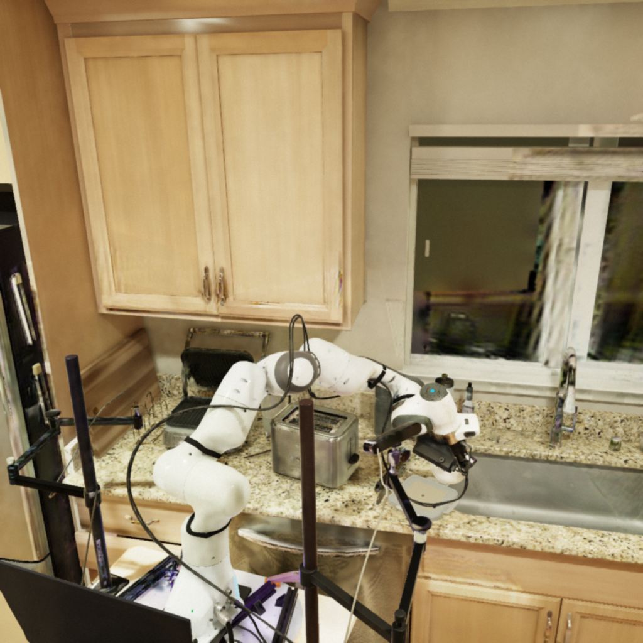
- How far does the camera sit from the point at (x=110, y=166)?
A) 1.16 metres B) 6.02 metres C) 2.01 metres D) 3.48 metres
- C
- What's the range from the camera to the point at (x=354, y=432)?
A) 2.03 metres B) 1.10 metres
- A
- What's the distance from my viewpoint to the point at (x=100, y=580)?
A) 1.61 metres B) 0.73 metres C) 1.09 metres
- A
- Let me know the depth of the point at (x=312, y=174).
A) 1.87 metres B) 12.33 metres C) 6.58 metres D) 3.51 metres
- A
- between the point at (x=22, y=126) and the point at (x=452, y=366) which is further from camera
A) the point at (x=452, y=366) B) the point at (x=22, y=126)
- A
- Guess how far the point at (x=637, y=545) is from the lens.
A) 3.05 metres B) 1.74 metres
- B
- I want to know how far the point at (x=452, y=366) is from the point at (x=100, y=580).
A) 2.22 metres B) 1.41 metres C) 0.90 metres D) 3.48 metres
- B
